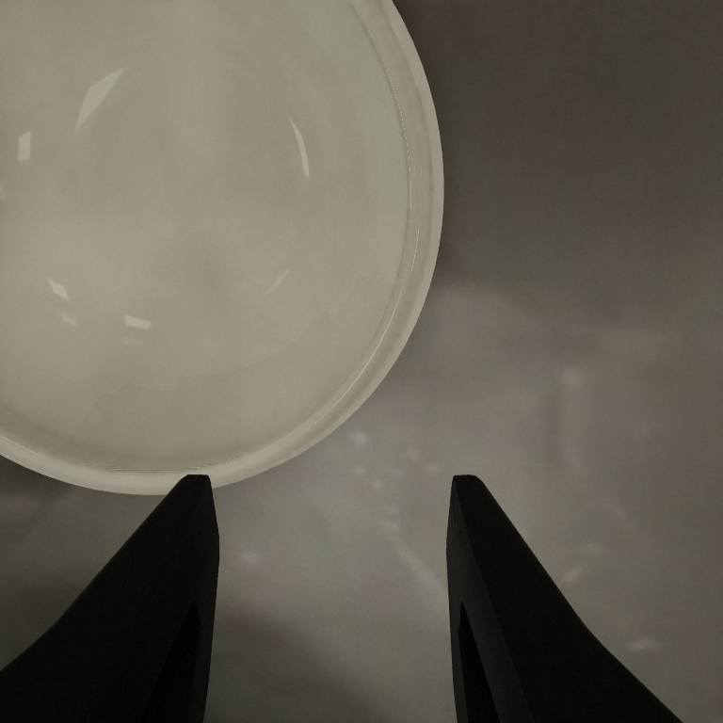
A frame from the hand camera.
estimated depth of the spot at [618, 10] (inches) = 7.1
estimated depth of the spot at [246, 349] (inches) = 7.8
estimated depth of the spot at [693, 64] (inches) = 7.1
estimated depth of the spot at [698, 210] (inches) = 7.5
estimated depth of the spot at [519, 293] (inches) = 7.9
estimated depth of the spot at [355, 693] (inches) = 9.4
